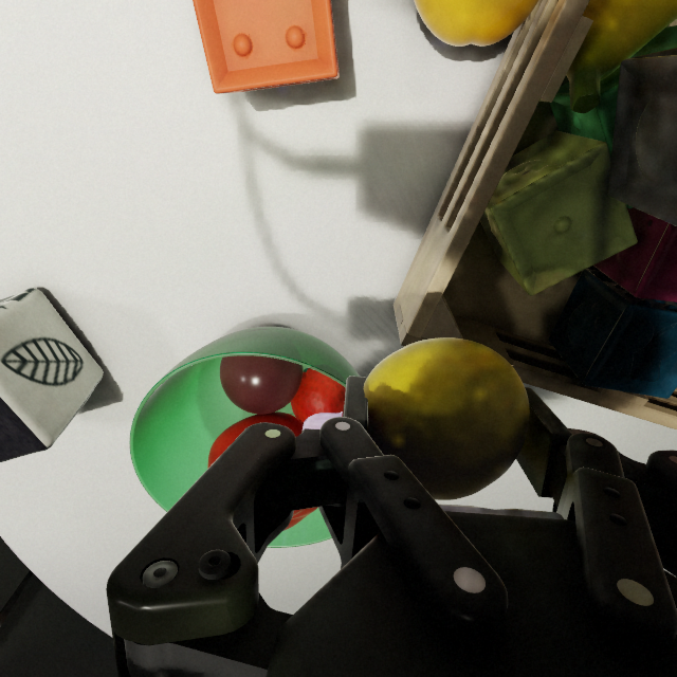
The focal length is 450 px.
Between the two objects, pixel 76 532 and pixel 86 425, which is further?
pixel 76 532

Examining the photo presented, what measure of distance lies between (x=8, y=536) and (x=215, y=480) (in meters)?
0.469

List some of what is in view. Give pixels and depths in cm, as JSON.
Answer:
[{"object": "lime block", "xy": [575, 218], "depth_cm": 21.2}, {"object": "yellow lemon", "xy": [442, 438], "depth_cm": 12.9}]

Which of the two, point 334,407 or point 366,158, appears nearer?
point 366,158

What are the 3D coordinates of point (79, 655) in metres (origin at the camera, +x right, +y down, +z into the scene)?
(-0.466, 0.570, 0.801)

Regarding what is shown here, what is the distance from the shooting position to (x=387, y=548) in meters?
0.083

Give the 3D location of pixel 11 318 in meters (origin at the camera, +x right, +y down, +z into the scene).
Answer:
(-0.191, -0.011, 0.260)

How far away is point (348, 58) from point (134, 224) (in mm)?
156

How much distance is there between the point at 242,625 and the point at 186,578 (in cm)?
1.2

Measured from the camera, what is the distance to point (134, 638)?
0.069 meters

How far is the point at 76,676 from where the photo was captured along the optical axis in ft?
2.538

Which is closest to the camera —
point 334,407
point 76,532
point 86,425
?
point 334,407

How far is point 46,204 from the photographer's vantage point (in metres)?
0.268

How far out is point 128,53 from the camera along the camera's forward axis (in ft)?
0.749

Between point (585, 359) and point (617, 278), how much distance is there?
0.050 m

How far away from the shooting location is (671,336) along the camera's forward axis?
0.240 metres

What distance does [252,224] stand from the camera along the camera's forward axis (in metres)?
0.272

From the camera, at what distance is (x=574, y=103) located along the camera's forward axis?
0.181 m
